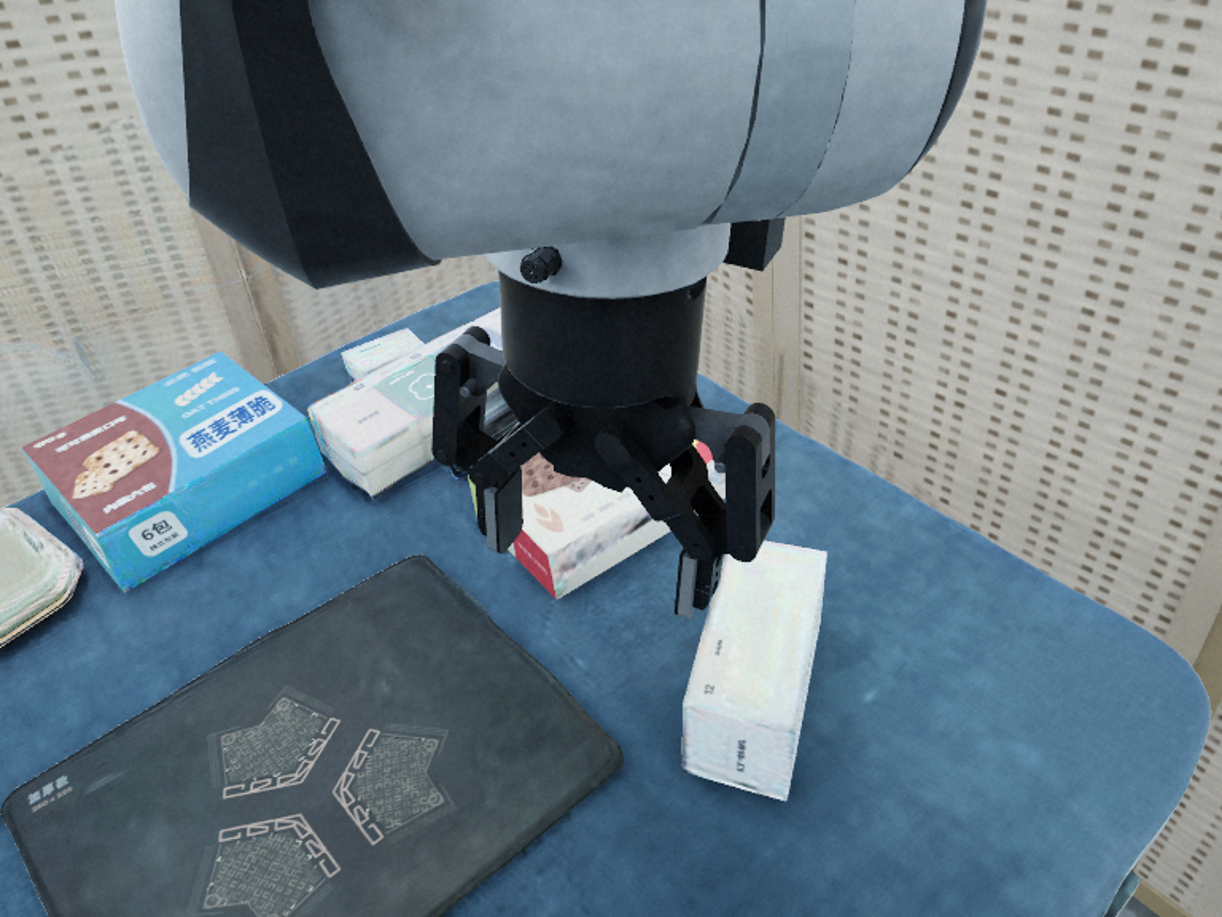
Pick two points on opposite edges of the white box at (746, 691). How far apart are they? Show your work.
Actual span ~ 14.1 cm
Opposite edges: (729, 784), (774, 543)
Span in pixels = sqrt((774 - 729)**2 + (784 - 543)**2) = 245 px
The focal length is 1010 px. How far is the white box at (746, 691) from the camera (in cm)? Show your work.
Distance from the camera = focal length * actual span / span in pixels = 1010 * 14.1 / 245 = 58.1 cm
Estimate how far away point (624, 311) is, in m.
0.332
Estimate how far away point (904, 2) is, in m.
0.193
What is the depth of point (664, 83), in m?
0.186
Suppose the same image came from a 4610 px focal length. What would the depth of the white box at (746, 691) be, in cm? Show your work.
Distance from the camera = focal length * actual span / span in pixels = 4610 * 14.1 / 245 = 265.3 cm
